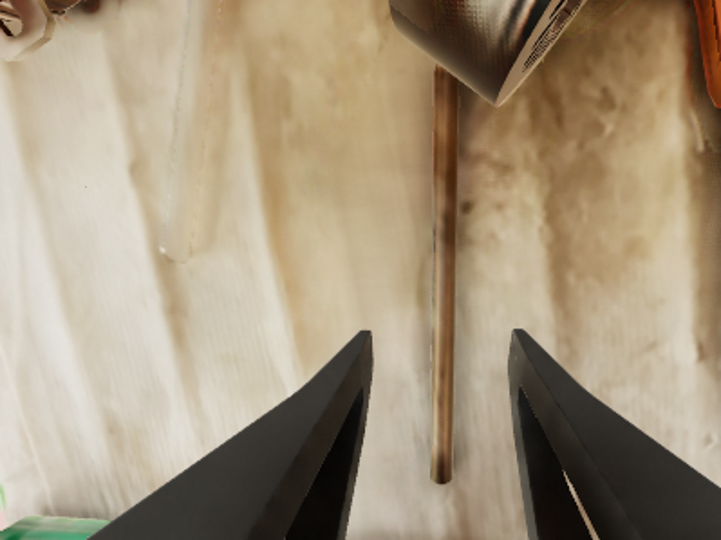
Operator: Can you estimate how far the brown rod @ [445, 125] is from point [335, 33]? No need to be exact. Use a full sentence.
Robot: As the crow flies, point [335, 33] to the brown rod @ [445, 125] is 5 cm.
Operator: Depth to the brown rod @ [445, 125], please. No need to be exact. Use a full sentence.
Robot: The camera's distance to the brown rod @ [445, 125] comes out to 13 cm.
Operator: How far do you reckon point [196, 127] is from point [44, 141]? No need to be exact. Use a full sentence.
Robot: Taking depth into account, point [196, 127] and point [44, 141] are 6 cm apart.
Operator: How far is point [449, 349] to point [658, 255]? No need to be exact. Use a full sentence.
Robot: The distance of point [449, 349] from point [658, 255] is about 8 cm.
Operator: distance point [414, 11] and point [73, 103]
No need to be exact. Use a full sentence.
Robot: The direct distance between point [414, 11] and point [73, 103] works out to 16 cm.
Operator: How far is point [73, 103] from me, looking through this camera? No need to be exact. Use a full sentence.
Robot: From the viewpoint of this photo, point [73, 103] is 18 cm away.
Operator: depth of point [449, 349]
No need to be exact. Use a full sentence.
Robot: In camera coordinates, point [449, 349] has a depth of 15 cm.
